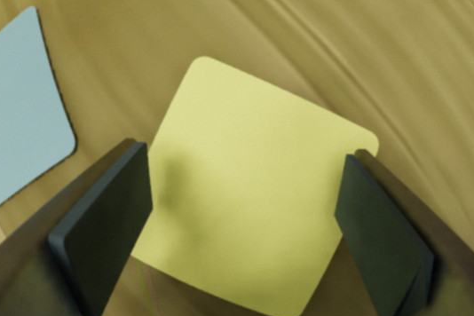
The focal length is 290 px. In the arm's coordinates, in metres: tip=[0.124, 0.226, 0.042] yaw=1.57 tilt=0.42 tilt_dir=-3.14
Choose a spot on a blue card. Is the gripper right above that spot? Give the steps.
Blue card: at (5, 141)
Going straight down, the gripper lands at: (244, 178)
Offset right in the image: about -0.105 m
Offset up in the image: about 0.006 m
Image right, in the arm's axes = (cos(yaw), sin(yaw)) = (cos(1.57), sin(1.57)) = (0.001, 1.000)
Image up, in the arm's axes = (-sin(yaw), cos(yaw)) = (-1.000, 0.001)
Move = offset right * image right + offset up * image up = -0.105 * (0.001, 1.000) + 0.006 * (-1.000, 0.001) = (-0.006, -0.105) m
Target = tip + move = (0.124, 0.226) + (-0.006, -0.105) = (0.118, 0.121) m
Distance to move = sqrt((-0.006)^2 + (-0.105)^2) = 0.105 m
Lined up (within 0.02 m)? 0.105 >= 0.02, so no
